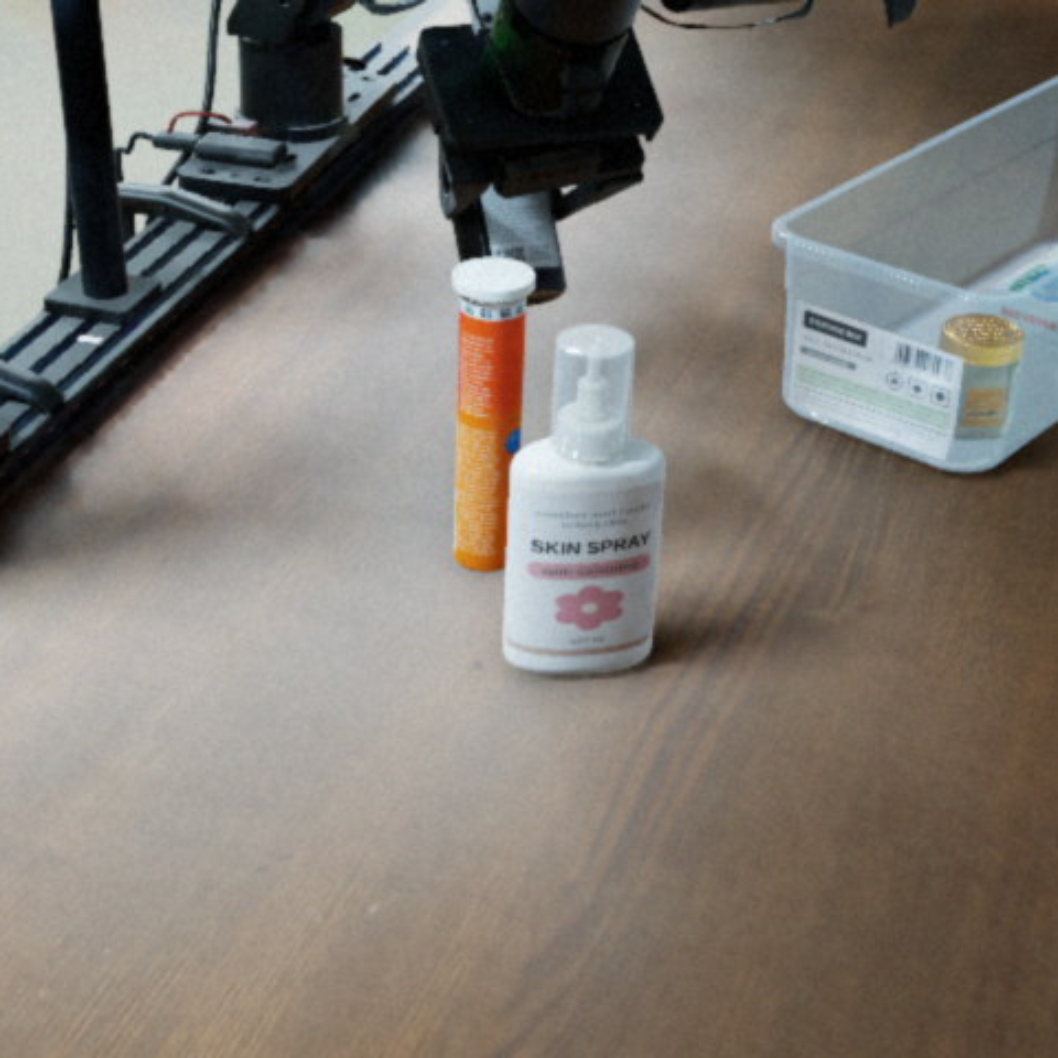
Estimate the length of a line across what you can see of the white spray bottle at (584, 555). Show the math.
Physical size ≈ 6.1 cm
Endpoints: (507, 552), (658, 558)
Size in pixels = √((658 − 507)² + (558 − 552)²) = 151 px
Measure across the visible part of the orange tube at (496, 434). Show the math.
Physical size ≈ 2.7 cm
Endpoints: (456, 433), (519, 435)
Size in pixels = √((519 − 456)² + (435 − 433)²) = 63 px
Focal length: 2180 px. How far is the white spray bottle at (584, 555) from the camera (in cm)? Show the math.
Depth = focal length × physical size / size in pixels = 2180 × 6.1 / 151 = 88.1 cm
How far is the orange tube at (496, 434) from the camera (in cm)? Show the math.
Depth = focal length × physical size / size in pixels = 2180 × 2.7 / 63 = 93.4 cm
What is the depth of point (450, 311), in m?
1.180
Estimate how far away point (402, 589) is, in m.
0.941
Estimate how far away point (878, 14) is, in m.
1.630
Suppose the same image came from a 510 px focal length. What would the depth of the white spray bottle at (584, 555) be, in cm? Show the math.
Depth = focal length × physical size / size in pixels = 510 × 6.1 / 151 = 20.6 cm
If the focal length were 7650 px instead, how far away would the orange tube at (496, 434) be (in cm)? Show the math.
Depth = focal length × physical size / size in pixels = 7650 × 2.7 / 63 = 327.9 cm
